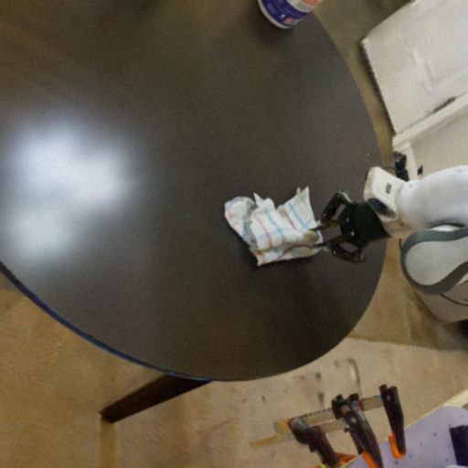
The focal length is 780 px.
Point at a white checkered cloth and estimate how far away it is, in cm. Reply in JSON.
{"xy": [251, 225], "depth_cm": 137.3}
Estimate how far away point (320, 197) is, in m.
1.571
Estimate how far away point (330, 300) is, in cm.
147.1
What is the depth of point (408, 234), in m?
1.290
